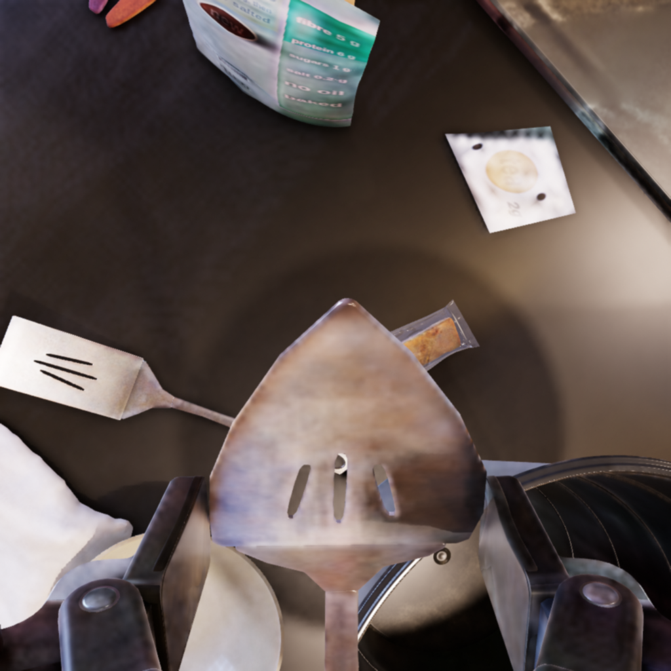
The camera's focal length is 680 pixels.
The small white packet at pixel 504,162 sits 22.5 inches from the camera.
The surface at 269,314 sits 21.8 inches from the camera.
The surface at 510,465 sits 15.3 inches from the camera.
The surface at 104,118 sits 21.0 inches from the camera.
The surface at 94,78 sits 20.9 inches from the camera.
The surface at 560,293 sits 23.0 inches from the camera.
